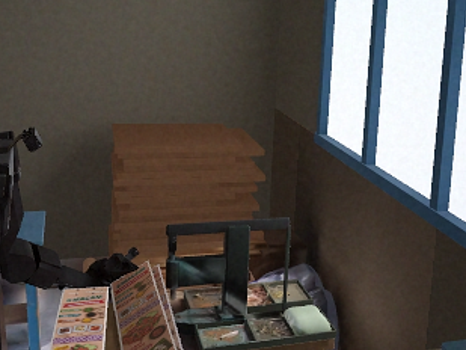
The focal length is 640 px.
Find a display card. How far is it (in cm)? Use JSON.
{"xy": [144, 326], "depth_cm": 168.7}
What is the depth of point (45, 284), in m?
1.925
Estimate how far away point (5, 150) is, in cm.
154.5
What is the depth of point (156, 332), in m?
1.636
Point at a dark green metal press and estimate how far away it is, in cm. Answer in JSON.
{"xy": [236, 291], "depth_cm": 177.1}
